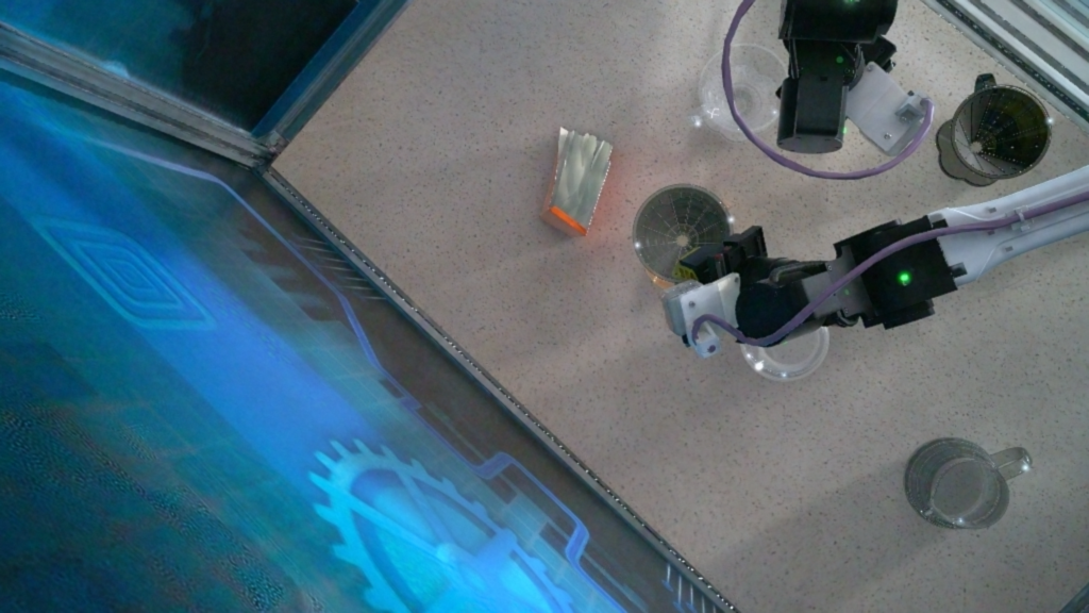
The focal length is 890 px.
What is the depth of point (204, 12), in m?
0.97
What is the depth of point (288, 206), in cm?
120.1
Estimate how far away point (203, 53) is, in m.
1.02
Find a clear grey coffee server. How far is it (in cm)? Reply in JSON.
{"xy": [944, 489], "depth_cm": 105.6}
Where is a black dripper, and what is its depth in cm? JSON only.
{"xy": [1011, 117], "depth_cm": 101.4}
